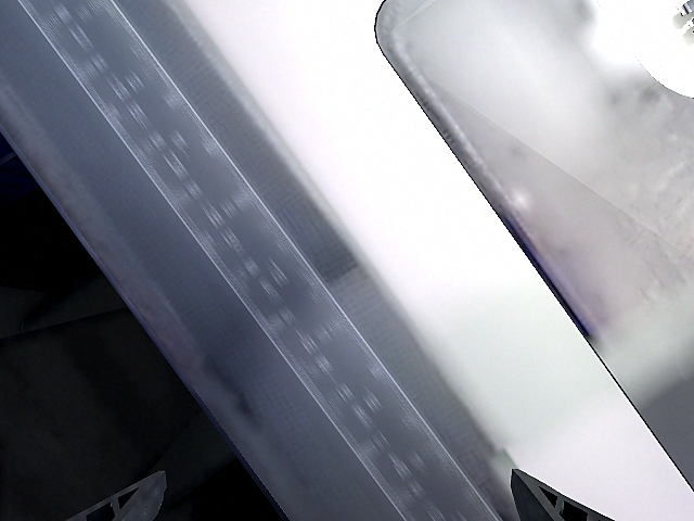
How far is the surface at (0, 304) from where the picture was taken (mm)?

It's about 821 mm away.

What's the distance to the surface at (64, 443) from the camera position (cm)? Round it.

37 cm or so.

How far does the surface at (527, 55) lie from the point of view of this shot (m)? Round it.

Roughly 0.23 m from the viewpoint.

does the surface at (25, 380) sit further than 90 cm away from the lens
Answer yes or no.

No

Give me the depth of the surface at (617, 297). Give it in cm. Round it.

Depth: 23 cm.

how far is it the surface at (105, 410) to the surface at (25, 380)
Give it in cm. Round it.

Roughly 7 cm.

